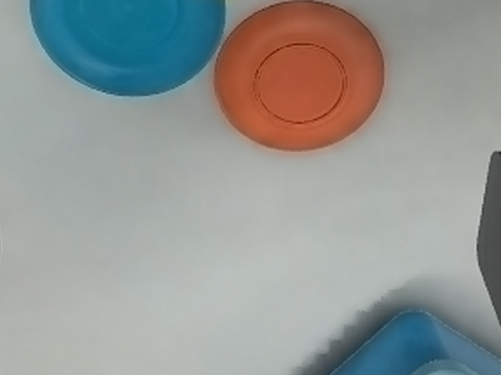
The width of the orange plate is 9.6 cm.
